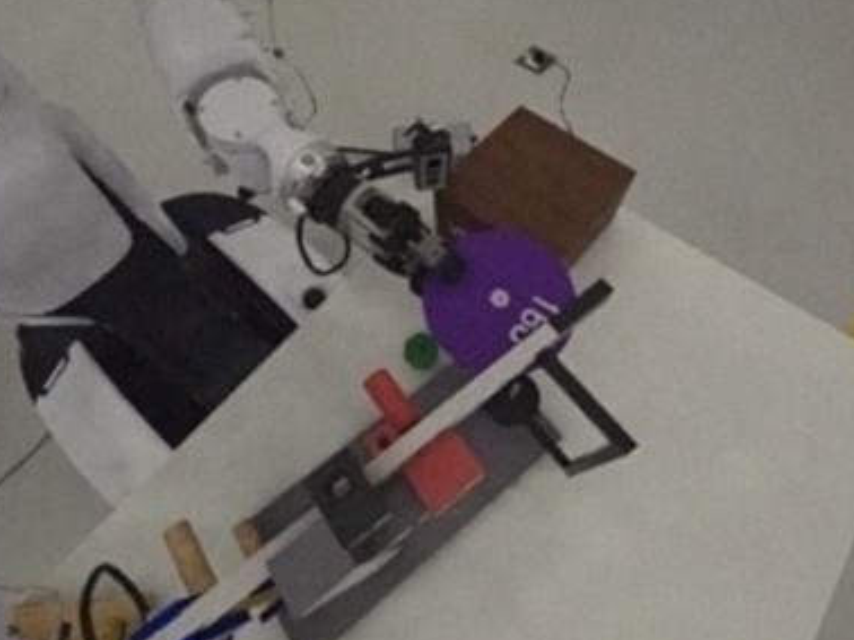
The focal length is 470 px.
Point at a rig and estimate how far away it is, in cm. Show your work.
Pixel: (502, 419)
Opposite edges: (349, 441), (426, 558)
Apparent size = sqrt((426 - 349)^2 + (558 - 441)^2) = 140 px
Actual size ≈ 13.8 cm
Depth = focal length * actual size / apparent size = 470 * 13.8 / 140 = 46.3 cm
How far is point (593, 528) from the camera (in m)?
0.479
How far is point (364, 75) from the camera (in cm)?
181.6
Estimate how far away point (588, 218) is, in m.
0.524
